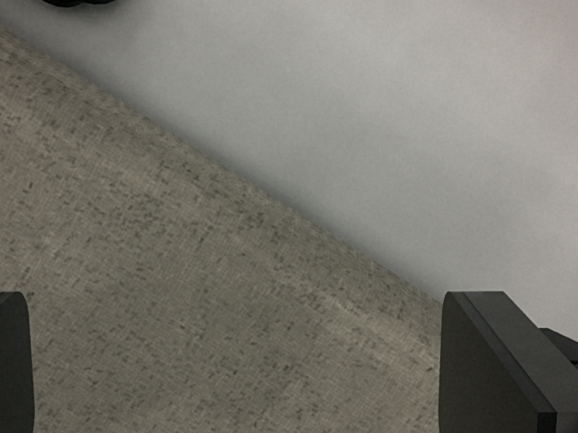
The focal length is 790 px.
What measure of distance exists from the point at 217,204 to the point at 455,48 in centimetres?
9.1

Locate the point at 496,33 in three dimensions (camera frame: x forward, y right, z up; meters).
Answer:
(0.237, 0.062, 0.055)

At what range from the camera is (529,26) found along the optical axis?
23.6 centimetres

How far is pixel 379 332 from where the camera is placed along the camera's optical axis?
0.672 ft

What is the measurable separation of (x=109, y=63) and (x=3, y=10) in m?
0.035

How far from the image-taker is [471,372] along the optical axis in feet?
0.288

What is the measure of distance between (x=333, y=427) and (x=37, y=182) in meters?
0.099

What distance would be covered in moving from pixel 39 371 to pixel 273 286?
65 mm

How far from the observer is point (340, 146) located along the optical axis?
9.56 inches

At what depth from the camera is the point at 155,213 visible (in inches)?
7.82

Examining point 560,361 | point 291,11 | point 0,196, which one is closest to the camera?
point 560,361

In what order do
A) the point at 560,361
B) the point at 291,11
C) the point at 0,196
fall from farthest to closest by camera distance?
the point at 291,11, the point at 0,196, the point at 560,361

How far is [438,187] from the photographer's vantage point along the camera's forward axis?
0.245 meters

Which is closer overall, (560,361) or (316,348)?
(560,361)

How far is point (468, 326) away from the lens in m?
0.089

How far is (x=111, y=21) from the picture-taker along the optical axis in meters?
0.236

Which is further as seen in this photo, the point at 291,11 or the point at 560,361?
the point at 291,11

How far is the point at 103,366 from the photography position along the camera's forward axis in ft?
0.675

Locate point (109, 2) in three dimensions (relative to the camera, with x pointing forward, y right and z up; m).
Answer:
(0.235, -0.053, 0.064)

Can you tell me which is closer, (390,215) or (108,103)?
(108,103)

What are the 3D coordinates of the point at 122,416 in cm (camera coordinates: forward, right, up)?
(20.8, -4.4, -5.3)

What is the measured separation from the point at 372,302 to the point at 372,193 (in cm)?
5.0

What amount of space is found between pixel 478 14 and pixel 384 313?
9.6 cm
